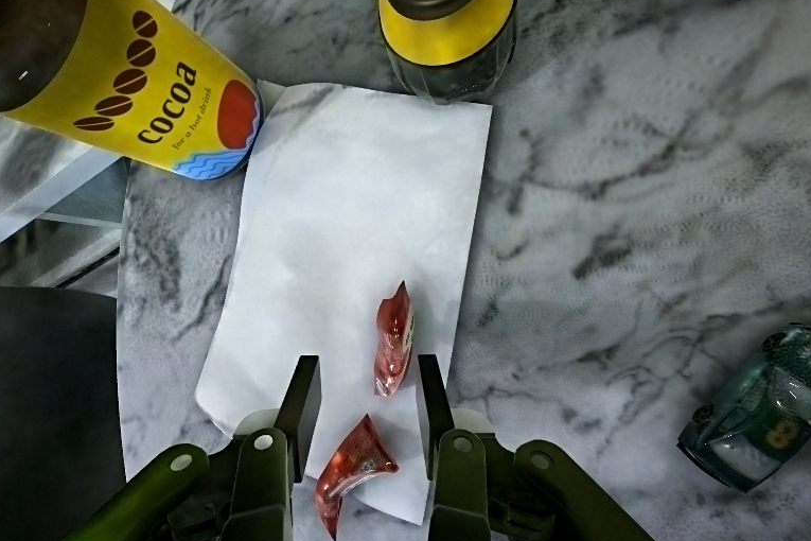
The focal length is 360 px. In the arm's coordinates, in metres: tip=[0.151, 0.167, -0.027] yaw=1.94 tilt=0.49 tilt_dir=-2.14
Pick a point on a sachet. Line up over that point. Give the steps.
Sachet: pixel (362, 446)
Spot straight below the gripper: (392, 357)
Error right in the image ≈ -0.018 m
Error up in the image ≈ -0.046 m
Image right, in the arm's axes = (cos(yaw), sin(yaw)) = (cos(1.94), sin(1.94)) = (-0.361, 0.933)
Image up, in the arm's axes = (-sin(yaw), cos(yaw)) = (-0.933, -0.361)
Move = error right × image right + error up × image up = -0.018 × (-0.361, 0.933) + (-0.046) × (-0.933, -0.361) = (0.049, 0.000) m
Target = tip + move = (0.151, 0.167) + (0.049, 0.000) = (0.200, 0.167) m
Distance to move = √(0.049² + 0.000²) = 0.049 m
Lined up to begin with (within 0.02 m)? 0.049 ≥ 0.02, so no
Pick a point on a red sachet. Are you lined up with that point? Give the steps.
Red sachet: pixel (401, 313)
Spot straight below the gripper: (392, 357)
Error right in the image ≈ 0.003 m
Error up in the image ≈ 0.020 m
Image right, in the arm's axes = (cos(yaw), sin(yaw)) = (cos(1.94), sin(1.94)) = (-0.361, 0.933)
Image up, in the arm's axes = (-sin(yaw), cos(yaw)) = (-0.933, -0.361)
Move = error right × image right + error up × image up = 0.003 × (-0.361, 0.933) + 0.020 × (-0.933, -0.361) = (-0.020, -0.004) m
Target = tip + move = (0.151, 0.167) + (-0.020, -0.004) = (0.131, 0.163) m
Distance to move = √((-0.020)² + (-0.004)²) = 0.02040 m
Lined up (within 0.02 m)? 0.02040 ≥ 0.02, so no
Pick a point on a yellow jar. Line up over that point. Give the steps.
Yellow jar: pixel (50, 0)
Spot straight below the gripper: (392, 357)
Error right in the image ≈ -0.096 m
Error up in the image ≈ 0.134 m
Image right, in the arm's axes = (cos(yaw), sin(yaw)) = (cos(1.94), sin(1.94)) = (-0.361, 0.933)
Image up, in the arm's axes = (-sin(yaw), cos(yaw)) = (-0.933, -0.361)
Move = error right × image right + error up × image up = -0.096 × (-0.361, 0.933) + 0.134 × (-0.933, -0.361) = (-0.090, -0.138) m
Target = tip + move = (0.151, 0.167) + (-0.090, -0.138) = (0.061, 0.029) m
Distance to move = √((-0.090)² + (-0.138)²) = 0.165 m
Lined up to begin with (within 0.02 m)? 0.165 ≥ 0.02, so no
